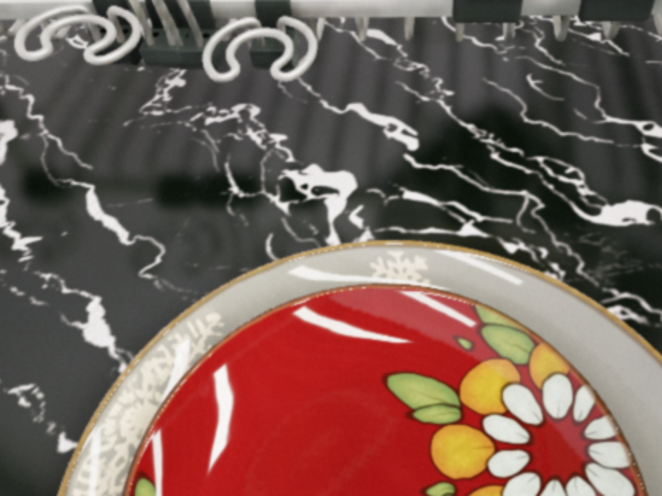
What's the distance to the silver metal dish rack at (179, 14) from the camera position?
A. 68.1 centimeters B. 46.5 centimeters C. 31.8 centimeters
-> C.
What's the distance to the surface at (316, 7) from the camera position?
A. 11.3 centimeters B. 50.5 centimeters C. 18.7 centimeters D. 30.7 centimeters
-> D.
What's the distance to the surface at (334, 138) from the camera position?
A. 34.5 centimeters B. 59.5 centimeters
-> A.
What's the distance to the surface at (536, 71) from the camera position?
A. 36.5 centimeters B. 17.4 centimeters
-> A.
What's the distance to the surface at (306, 77) from the camera position?
A. 18.3 centimeters B. 38.3 centimeters
-> B.
What's the distance to the surface at (401, 456) from the camera position?
A. 207.3 centimeters B. 45.6 centimeters C. 21.4 centimeters D. 97.2 centimeters
-> C.
depth from camera for the surface at (277, 381)
A. 48.9 centimeters B. 102.7 centimeters C. 215.6 centimeters D. 23.3 centimeters
-> D.
If you stretched a string from the surface at (277, 381) straight to the silver metal dish rack at (179, 14), how long would it be?
A. 10.0 centimeters B. 19.2 centimeters
-> B.
